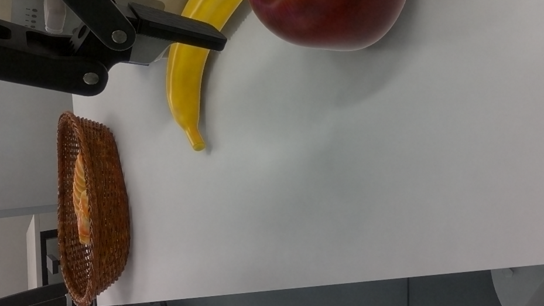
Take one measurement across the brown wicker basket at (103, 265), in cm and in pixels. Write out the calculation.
True span ≈ 29.4 cm
Opposite edges: (93, 120), (94, 298)
Span in pixels = √((94 - 93)² + (298 - 120)²) = 178 px
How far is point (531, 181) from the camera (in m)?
0.136
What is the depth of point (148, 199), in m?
0.473
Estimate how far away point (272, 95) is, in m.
0.262
